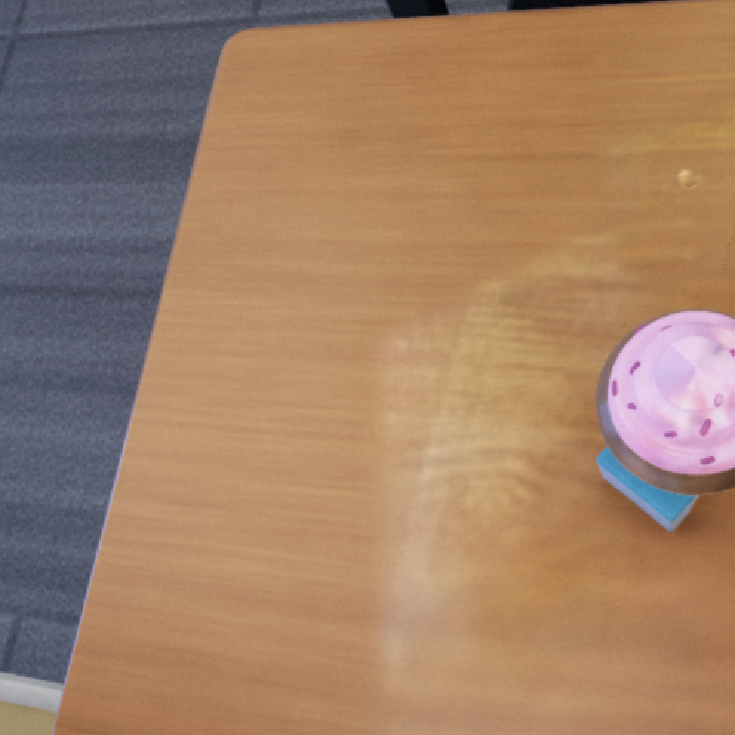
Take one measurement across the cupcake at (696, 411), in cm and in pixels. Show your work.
True span ~ 5.0 cm
Edges: (696, 308), (696, 494)
Span in pixels = 494 - 308 = 186 px
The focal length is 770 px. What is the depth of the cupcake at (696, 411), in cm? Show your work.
Depth = focal length * true span / span in pixels = 770 * 5.0 / 186 = 20.7 cm
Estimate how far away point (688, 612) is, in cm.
25.1
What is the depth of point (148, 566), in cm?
30.3
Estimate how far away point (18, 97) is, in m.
1.386
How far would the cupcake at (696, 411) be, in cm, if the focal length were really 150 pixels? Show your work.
Depth = focal length * true span / span in pixels = 150 * 5.0 / 186 = 4.0 cm
